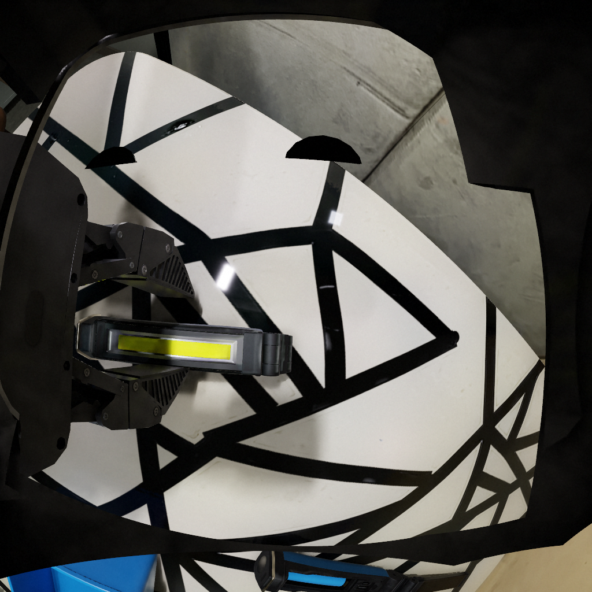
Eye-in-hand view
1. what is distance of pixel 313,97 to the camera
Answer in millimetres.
Approximately 358 millimetres
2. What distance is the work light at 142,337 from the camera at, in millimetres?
Approximately 179 millimetres
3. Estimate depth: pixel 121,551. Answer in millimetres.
Approximately 9 millimetres
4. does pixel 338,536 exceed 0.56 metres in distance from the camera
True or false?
False
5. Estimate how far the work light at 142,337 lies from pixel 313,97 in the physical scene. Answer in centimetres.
Approximately 37.6 centimetres
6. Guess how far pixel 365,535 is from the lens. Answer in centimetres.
Approximately 22.7 centimetres
